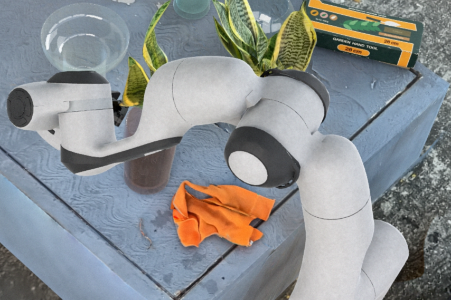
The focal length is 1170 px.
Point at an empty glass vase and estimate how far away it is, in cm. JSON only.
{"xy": [79, 35], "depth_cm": 255.9}
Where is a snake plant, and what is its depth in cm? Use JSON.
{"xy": [268, 52], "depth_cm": 251.7}
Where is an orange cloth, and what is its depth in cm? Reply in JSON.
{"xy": [193, 218], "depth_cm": 241.8}
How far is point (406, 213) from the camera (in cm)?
285.8
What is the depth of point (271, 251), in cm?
241.3
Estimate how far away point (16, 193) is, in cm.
247.2
